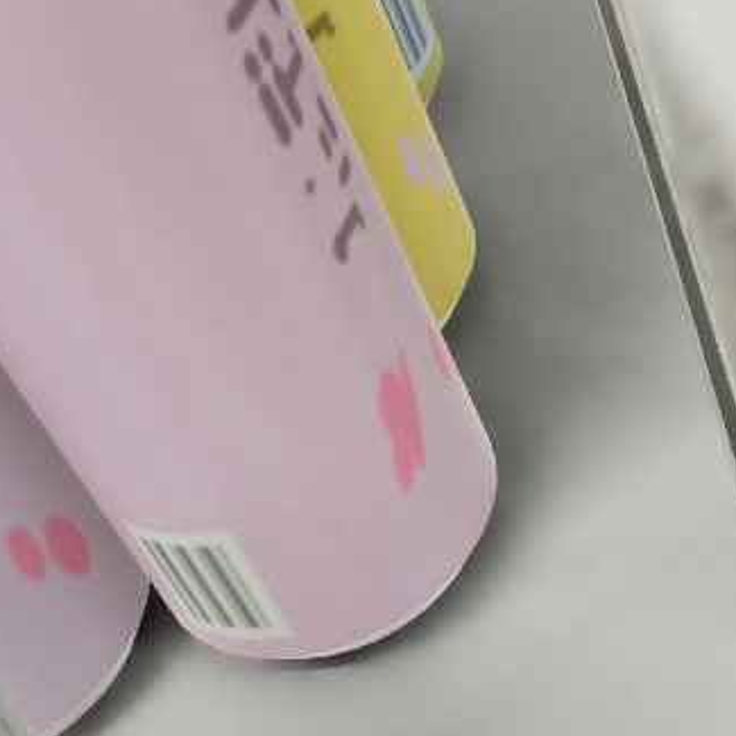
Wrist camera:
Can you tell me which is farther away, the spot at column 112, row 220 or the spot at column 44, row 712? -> The spot at column 44, row 712 sits farther back.
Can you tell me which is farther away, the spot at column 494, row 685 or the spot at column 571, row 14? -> The spot at column 571, row 14 sits farther back.
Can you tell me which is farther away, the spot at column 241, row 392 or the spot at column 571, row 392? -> The spot at column 571, row 392 sits farther back.
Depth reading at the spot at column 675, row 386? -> Somewhere near 29.0 cm.
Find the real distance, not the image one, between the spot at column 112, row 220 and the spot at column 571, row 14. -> Estimated: 18.4 cm.
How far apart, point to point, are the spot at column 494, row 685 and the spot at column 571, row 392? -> It's about 5.7 cm.
